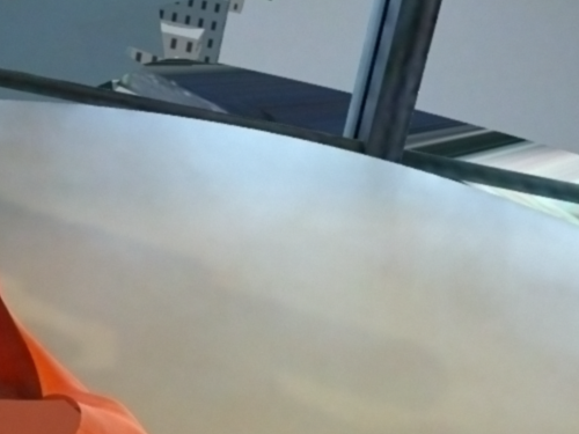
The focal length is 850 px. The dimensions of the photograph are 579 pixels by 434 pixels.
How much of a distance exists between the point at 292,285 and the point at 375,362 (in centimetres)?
8.8

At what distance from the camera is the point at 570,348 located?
1.759ft

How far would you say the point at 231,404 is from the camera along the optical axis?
39.1 cm

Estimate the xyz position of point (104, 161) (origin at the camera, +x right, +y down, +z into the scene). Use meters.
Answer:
(-0.146, -0.044, 0.661)

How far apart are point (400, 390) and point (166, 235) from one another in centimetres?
19.4

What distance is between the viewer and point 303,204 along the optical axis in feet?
2.21

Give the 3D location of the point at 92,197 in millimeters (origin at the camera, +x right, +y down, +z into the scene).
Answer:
(-139, -14, 585)

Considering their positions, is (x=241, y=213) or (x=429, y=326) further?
(x=241, y=213)

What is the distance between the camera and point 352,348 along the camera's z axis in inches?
18.46

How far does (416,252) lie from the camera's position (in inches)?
24.82

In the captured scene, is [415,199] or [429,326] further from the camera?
[415,199]

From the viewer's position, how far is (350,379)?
0.44 m

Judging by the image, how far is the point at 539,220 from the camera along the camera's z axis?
0.78 m

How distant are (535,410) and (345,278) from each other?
0.15 meters

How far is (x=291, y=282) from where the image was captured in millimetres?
530

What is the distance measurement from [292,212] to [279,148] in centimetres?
17.0

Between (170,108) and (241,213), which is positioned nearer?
(241,213)

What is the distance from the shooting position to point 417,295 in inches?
21.95

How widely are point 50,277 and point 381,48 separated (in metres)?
1.09

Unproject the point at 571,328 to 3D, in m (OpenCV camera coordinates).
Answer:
(0.183, 0.072, 0.567)

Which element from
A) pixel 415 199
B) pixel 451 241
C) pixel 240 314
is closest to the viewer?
pixel 240 314

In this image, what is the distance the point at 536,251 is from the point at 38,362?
1.606ft

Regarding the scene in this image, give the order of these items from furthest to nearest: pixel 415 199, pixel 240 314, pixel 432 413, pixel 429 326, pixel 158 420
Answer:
pixel 415 199 → pixel 429 326 → pixel 240 314 → pixel 432 413 → pixel 158 420
